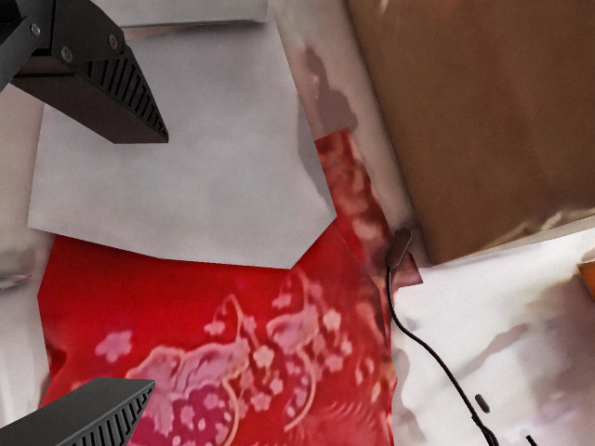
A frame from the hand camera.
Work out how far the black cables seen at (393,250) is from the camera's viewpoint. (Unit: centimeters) 29.7 cm
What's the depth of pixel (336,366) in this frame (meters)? 0.273 m
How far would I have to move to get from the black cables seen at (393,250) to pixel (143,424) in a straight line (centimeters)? 21.4 cm
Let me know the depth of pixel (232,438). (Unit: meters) 0.250 m
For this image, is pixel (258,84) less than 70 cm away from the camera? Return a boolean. true
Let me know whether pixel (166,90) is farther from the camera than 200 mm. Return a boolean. true
